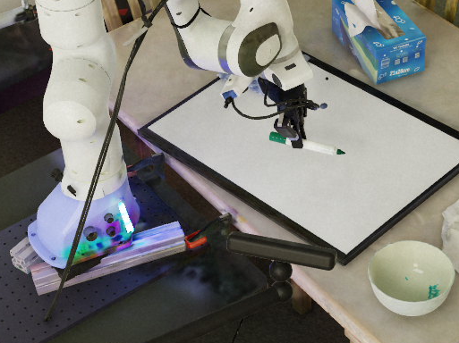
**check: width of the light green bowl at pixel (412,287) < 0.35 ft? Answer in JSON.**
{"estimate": false}

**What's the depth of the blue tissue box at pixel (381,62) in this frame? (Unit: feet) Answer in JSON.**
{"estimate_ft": 8.7}

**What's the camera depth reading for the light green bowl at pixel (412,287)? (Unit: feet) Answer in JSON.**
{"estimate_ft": 7.3}

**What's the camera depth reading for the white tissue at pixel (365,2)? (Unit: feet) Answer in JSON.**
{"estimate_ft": 8.9}

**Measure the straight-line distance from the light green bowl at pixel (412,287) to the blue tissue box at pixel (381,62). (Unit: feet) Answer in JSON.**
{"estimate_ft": 2.0}

